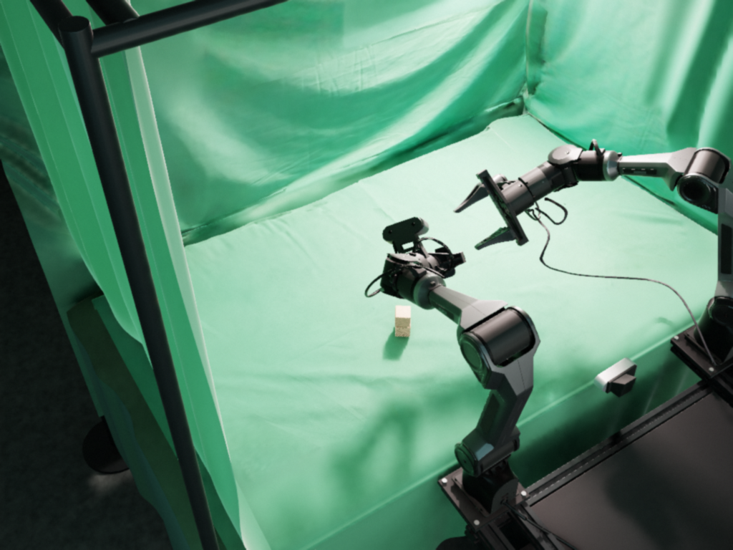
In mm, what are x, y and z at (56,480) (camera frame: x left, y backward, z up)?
(840, -2309, -556)

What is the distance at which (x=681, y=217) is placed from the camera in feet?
6.448

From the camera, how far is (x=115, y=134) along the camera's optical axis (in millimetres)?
666

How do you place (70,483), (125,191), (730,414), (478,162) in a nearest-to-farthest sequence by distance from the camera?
(125,191)
(730,414)
(478,162)
(70,483)

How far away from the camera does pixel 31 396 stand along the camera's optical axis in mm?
2489

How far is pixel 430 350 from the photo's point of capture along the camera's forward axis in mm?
1691

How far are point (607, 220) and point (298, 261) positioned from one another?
714 millimetres

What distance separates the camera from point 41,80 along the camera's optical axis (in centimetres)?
118.9

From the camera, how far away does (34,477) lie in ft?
7.589

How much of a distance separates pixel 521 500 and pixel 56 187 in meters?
0.966

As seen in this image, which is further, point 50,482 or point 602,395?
point 50,482

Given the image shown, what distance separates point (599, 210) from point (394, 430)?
773 mm

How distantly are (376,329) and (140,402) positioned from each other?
1.574ft

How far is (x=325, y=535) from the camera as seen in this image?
143.6 cm

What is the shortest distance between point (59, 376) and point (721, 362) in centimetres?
183.6

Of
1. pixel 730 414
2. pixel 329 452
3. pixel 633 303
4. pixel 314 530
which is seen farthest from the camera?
pixel 633 303

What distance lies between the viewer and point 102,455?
2.348 metres

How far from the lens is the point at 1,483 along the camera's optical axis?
2300 mm

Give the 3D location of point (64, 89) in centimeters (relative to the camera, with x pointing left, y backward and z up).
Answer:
(39.8, -111.9, 24.4)

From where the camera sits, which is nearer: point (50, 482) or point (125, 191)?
point (125, 191)

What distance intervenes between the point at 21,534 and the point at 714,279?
1807 mm

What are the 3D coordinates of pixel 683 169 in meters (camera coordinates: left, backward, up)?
(-0.549, -1.472, 0.183)
